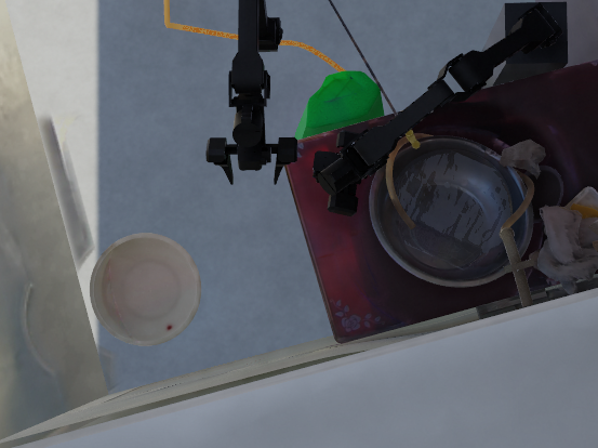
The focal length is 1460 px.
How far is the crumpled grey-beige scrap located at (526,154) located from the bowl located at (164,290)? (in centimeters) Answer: Approximately 143 cm.
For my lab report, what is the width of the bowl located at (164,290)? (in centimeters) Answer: Approximately 33 cm.
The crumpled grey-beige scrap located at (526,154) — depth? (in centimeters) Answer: Approximately 329 cm.
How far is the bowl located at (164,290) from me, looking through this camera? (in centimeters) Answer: Approximately 436 cm.
